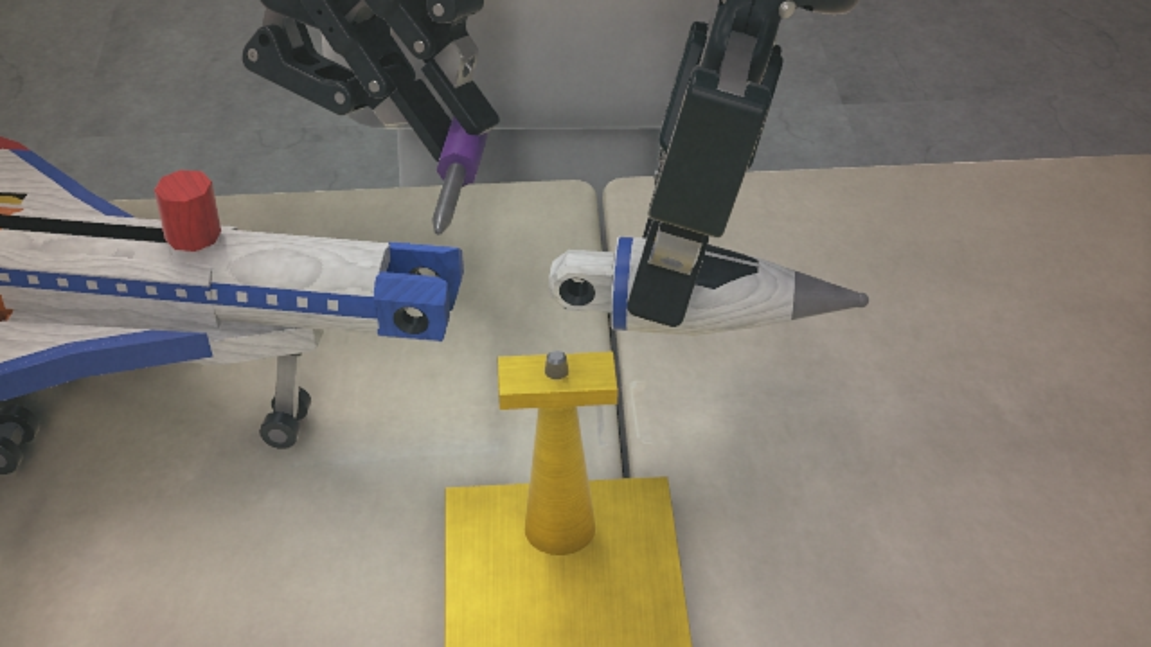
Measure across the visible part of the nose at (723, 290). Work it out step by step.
Physical span ≈ 12.1 cm
Edge pixels: (548, 278), (868, 301)
Apparent span = √((868 - 548)² + (301 - 278)²) = 321 px
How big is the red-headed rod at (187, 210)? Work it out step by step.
Physical span ≈ 3.1 cm
Edge pixels: (179, 171), (197, 251)
Apparent span = √((197 - 179)² + (251 - 171)²) = 82 px
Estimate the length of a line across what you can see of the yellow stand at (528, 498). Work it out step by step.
Physical span ≈ 9.0 cm
Edge pixels: (444, 498), (670, 498)
Apparent span = 670 - 444 = 226 px
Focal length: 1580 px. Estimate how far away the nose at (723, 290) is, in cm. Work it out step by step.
Distance = focal length × physical span / apparent span = 1580 × 12.1 / 321 = 59.6 cm
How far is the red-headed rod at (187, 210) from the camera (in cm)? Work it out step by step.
Distance = focal length × physical span / apparent span = 1580 × 3.1 / 82 = 59.7 cm
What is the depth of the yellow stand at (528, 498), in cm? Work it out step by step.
Distance = focal length × physical span / apparent span = 1580 × 9.0 / 226 = 62.9 cm
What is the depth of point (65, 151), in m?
2.42
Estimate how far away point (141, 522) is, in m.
0.64
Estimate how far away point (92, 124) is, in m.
2.47
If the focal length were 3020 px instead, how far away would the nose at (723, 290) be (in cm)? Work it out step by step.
Distance = focal length × physical span / apparent span = 3020 × 12.1 / 321 = 113.8 cm
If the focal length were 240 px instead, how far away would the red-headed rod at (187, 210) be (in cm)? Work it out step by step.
Distance = focal length × physical span / apparent span = 240 × 3.1 / 82 = 9.1 cm
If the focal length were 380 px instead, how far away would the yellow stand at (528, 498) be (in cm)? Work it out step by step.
Distance = focal length × physical span / apparent span = 380 × 9.0 / 226 = 15.1 cm
